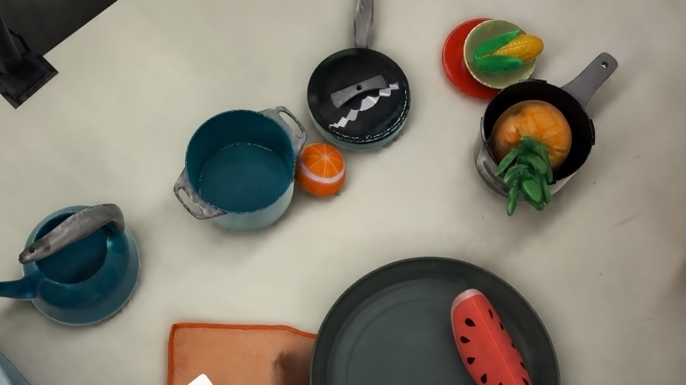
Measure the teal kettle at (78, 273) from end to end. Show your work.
Actual size ≈ 12.0 cm
Edges: (30, 233), (119, 308)
Size in pixels = √((119 - 30)² + (308 - 233)²) = 116 px
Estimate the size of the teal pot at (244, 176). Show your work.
Actual size ≈ 12.9 cm
Edges: (221, 226), (259, 111)
Size in pixels = √((259 - 221)² + (226 - 111)²) = 121 px
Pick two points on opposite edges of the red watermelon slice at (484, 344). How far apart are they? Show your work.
Actual size ≈ 5.2 cm
Edges: (461, 356), (507, 333)
Size in pixels = √((507 - 461)² + (356 - 333)²) = 51 px
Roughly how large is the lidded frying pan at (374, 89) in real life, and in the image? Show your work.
Actual size ≈ 11.4 cm
Edges: (306, 95), (410, 95)
Size in pixels = 410 - 306 = 104 px
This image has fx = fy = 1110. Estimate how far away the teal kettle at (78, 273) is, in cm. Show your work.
Distance from the camera = focal length × actual size / size in pixels = 1110 × 12.0 / 116 = 114.8 cm
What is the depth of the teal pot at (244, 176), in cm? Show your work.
Distance from the camera = focal length × actual size / size in pixels = 1110 × 12.9 / 121 = 118.3 cm
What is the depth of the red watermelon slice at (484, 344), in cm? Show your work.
Distance from the camera = focal length × actual size / size in pixels = 1110 × 5.2 / 51 = 113.2 cm
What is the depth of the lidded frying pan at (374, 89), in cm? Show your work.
Distance from the camera = focal length × actual size / size in pixels = 1110 × 11.4 / 104 = 121.7 cm
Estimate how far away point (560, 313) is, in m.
1.171
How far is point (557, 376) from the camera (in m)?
1.112
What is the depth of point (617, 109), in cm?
124.8
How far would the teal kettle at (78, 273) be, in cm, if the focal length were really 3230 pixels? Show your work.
Distance from the camera = focal length × actual size / size in pixels = 3230 × 12.0 / 116 = 334.1 cm
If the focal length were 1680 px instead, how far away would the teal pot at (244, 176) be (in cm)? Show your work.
Distance from the camera = focal length × actual size / size in pixels = 1680 × 12.9 / 121 = 179.1 cm
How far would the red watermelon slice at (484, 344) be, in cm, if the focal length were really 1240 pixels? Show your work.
Distance from the camera = focal length × actual size / size in pixels = 1240 × 5.2 / 51 = 126.4 cm
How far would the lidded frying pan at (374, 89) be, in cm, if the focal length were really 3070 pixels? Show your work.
Distance from the camera = focal length × actual size / size in pixels = 3070 × 11.4 / 104 = 336.5 cm
